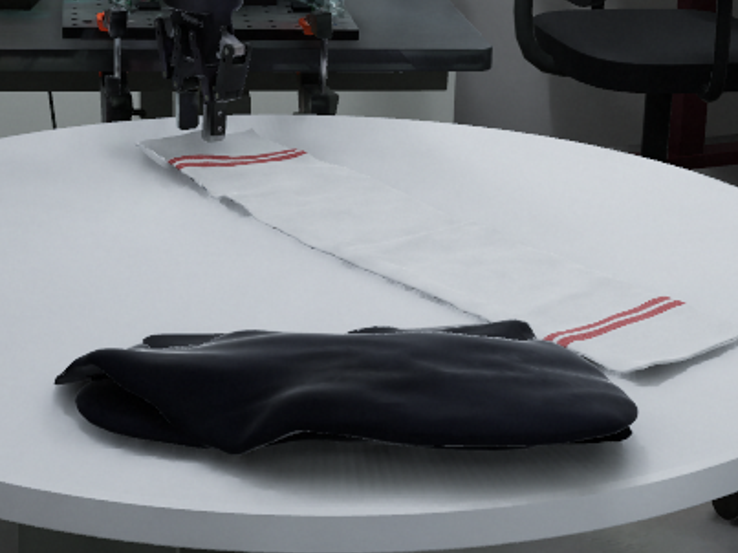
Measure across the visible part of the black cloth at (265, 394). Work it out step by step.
True span ~ 34.6 cm
Edge pixels: (75, 402), (611, 381)
Span in pixels = sqrt((611 - 75)**2 + (402 - 381)**2) = 536 px
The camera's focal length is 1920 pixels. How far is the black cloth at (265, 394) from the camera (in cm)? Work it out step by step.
Distance from the camera = focal length * true span / span in pixels = 1920 * 34.6 / 536 = 123.9 cm
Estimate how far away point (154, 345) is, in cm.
135.4
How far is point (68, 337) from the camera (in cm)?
136.9
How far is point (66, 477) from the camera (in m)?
1.16
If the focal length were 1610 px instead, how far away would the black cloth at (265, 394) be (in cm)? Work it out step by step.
Distance from the camera = focal length * true span / span in pixels = 1610 * 34.6 / 536 = 103.9 cm
